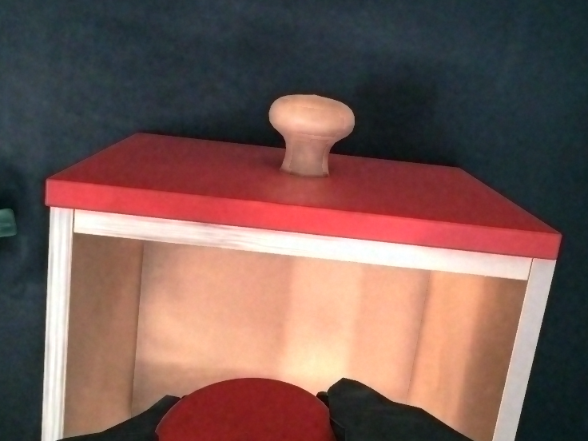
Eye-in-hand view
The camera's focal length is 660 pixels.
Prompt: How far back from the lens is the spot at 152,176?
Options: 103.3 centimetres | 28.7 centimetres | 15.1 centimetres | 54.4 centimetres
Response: 15.1 centimetres

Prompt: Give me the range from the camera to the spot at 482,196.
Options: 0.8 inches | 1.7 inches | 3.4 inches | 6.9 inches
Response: 6.9 inches

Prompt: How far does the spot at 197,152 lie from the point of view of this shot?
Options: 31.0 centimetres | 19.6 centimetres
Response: 19.6 centimetres

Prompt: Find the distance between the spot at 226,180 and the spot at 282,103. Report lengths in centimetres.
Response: 2.8 centimetres

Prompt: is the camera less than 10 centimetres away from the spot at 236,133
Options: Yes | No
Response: No

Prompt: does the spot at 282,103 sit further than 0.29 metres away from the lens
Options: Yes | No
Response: No

